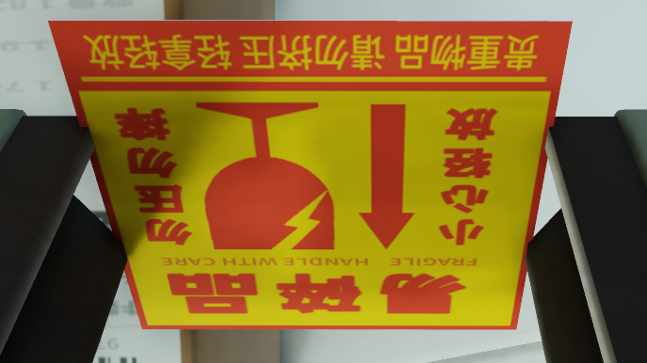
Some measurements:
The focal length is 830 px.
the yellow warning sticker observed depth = 0.09 m
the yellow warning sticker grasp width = 0.05 m
